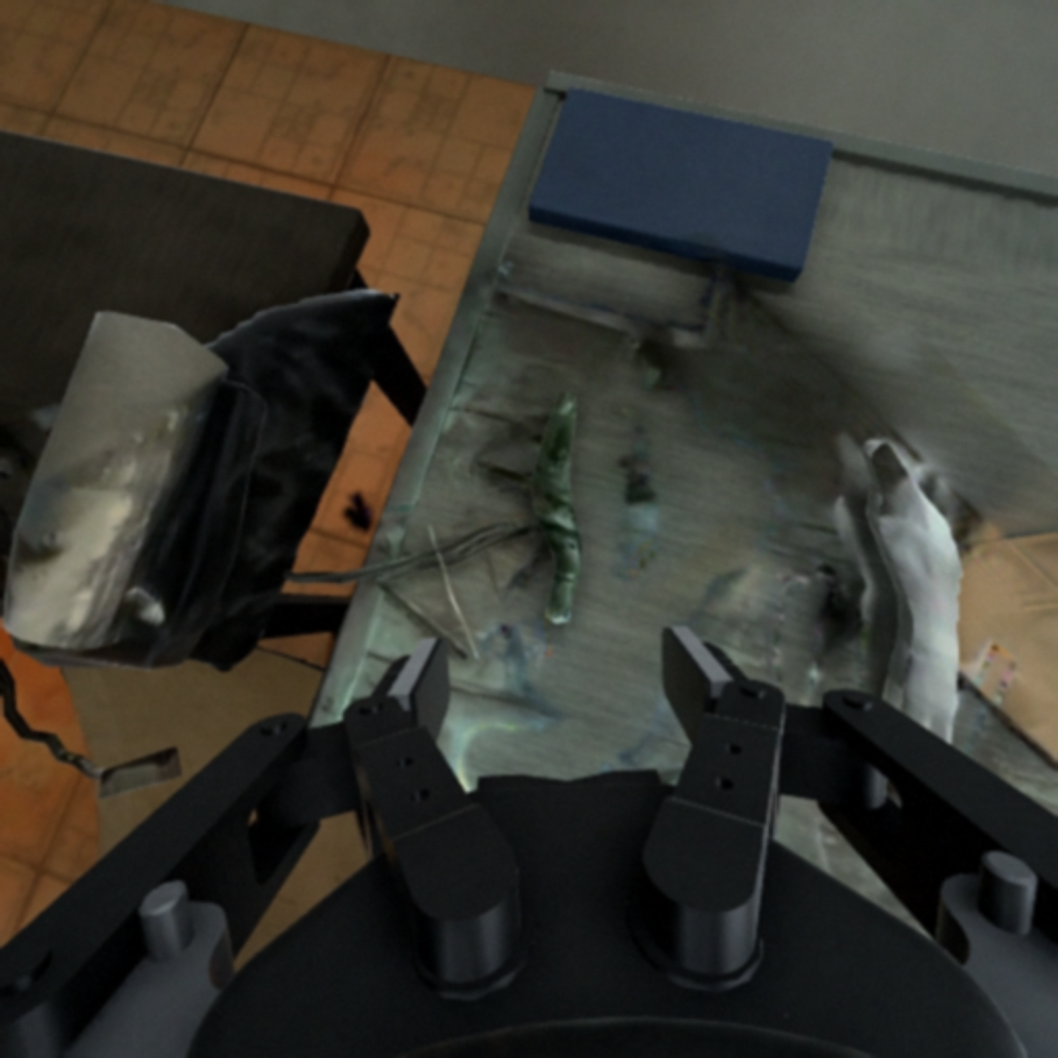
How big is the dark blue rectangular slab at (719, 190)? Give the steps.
Real size ~ 17.8 cm
Opposite edges: (547, 150), (816, 213)
Size in pixels = sqrt((816 - 547)**2 + (213 - 150)**2) = 276 px
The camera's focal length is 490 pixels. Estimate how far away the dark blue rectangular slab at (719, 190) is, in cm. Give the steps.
Depth = focal length * real size / size in pixels = 490 * 17.8 / 276 = 31.6 cm
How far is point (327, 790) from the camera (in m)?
0.101
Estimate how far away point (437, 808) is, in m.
0.069
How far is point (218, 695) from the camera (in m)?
0.474
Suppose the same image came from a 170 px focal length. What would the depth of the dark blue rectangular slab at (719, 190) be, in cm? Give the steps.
Depth = focal length * real size / size in pixels = 170 * 17.8 / 276 = 11.0 cm
